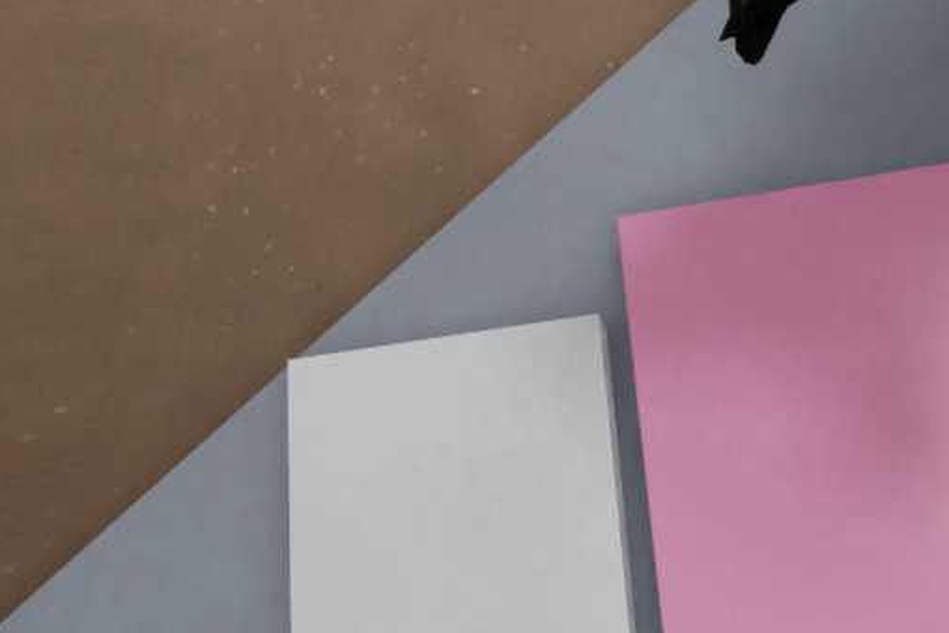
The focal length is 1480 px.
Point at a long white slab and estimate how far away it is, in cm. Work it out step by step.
Position in the image: (428, 546)
Edge pixels: (289, 592), (631, 587)
Span in pixels = sqrt((631 - 289)^2 + (592 - 587)^2) = 342 px
True span: about 10.7 cm
Distance = focal length * true span / span in pixels = 1480 * 10.7 / 342 = 46.3 cm
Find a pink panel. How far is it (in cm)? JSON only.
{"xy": [839, 421], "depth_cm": 44.9}
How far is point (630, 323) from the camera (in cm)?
47.1
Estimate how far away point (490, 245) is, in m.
0.507
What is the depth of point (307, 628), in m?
0.454
